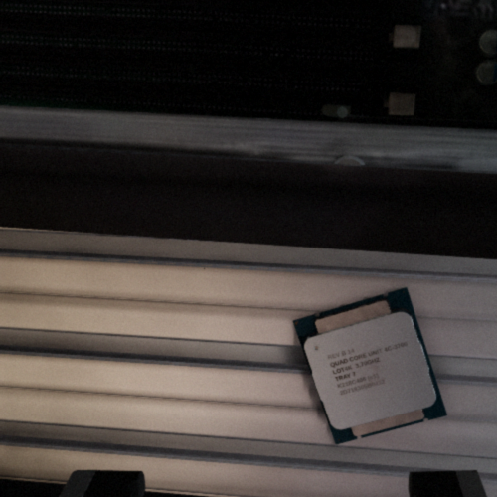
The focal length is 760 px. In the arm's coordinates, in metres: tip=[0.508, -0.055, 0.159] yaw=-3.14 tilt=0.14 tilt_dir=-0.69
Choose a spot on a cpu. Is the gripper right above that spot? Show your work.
Cpu: pixel (400, 390)
Where the gripper would land: (328, 333)
Gap right in the image ≈ 0.027 m
Gap up in the image ≈ -0.021 m
Image right, in the arm's axes = (cos(yaw), sin(yaw)) = (cos(-3.14), sin(-3.14)) = (-1.000, -0.002)
Image up, in the arm's axes = (-sin(yaw), cos(yaw)) = (0.002, -1.000)
Move = gap right * image right + gap up * image up = 0.027 * (-1.000, -0.002) + (-0.021) * (0.002, -1.000) = (-0.027, 0.021) m
Target = tip + move = (0.508, -0.055) + (-0.027, 0.021) = (0.481, -0.034) m
Distance to move = sqrt((-0.027)^2 + 0.021^2) = 0.034 m
Lined up (within 0.02 m)? 0.034 >= 0.02, so no
